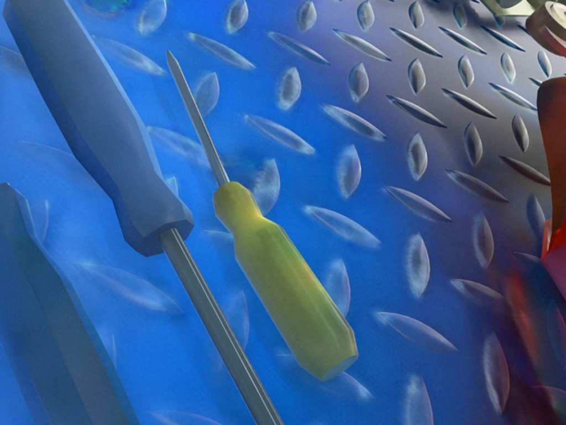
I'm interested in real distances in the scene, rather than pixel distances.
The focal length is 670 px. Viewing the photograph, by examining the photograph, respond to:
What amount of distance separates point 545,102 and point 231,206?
5.34 inches

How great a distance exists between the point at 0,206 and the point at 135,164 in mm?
41

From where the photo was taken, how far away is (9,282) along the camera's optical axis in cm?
15.3

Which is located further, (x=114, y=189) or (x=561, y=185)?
(x=561, y=185)

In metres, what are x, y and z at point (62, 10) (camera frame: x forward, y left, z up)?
(0.215, 0.071, 0.065)

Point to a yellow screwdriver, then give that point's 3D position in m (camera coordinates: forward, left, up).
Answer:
(314, 347), at (0.180, -0.009, -0.036)

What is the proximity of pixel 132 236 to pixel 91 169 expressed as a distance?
0.085 feet

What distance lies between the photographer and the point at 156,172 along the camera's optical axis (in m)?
0.19

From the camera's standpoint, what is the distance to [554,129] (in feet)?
0.81

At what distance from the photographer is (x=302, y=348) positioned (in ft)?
0.60

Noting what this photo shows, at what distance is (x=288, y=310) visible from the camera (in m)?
0.19

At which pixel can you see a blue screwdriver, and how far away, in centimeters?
[48, 24], 20.9 centimeters

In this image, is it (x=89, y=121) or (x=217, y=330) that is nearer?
(x=217, y=330)

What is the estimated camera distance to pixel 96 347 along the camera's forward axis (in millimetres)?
149

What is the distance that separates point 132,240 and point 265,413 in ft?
0.19

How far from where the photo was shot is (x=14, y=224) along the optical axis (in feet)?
0.53

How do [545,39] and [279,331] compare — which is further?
[545,39]

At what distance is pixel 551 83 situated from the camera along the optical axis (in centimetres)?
26.5

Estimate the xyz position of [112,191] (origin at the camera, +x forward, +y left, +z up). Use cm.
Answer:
(19.1, 4.9, 0.6)
